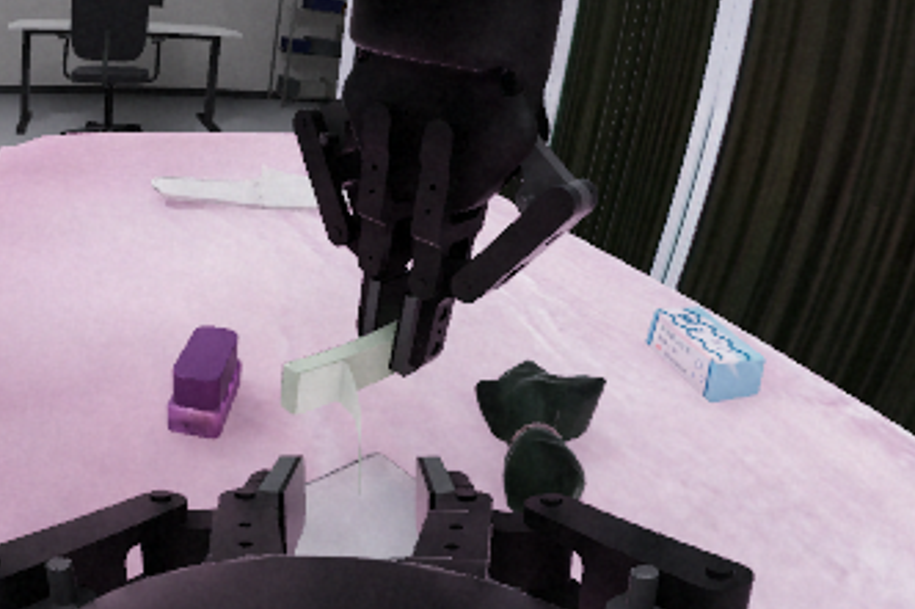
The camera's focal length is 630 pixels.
Robot hand: nearer to the black bundled cloth at pixel (x=530, y=422) or to the curved light green block at pixel (x=359, y=356)? the curved light green block
How should I move, left or right, to get my gripper in line with the purple block at pixel (x=210, y=345)? left
Please say distance from gripper finger tip until point (x=522, y=230). 3.9 in
What's the horizontal offset of point (x=202, y=384) from the tool tip in this view? left 3.5 in
If the hand keeps moving straight where it points, how far until the fingertips are level with point (x=202, y=384)? 6.2 in
I'm trying to aim at point (x=348, y=367) — tell me the sideways and up/down shift. left 0.2 in, then up 1.2 in
What's the forward offset of the purple block at pixel (x=210, y=345) from the fingertips along the tool axis? 7.4 in
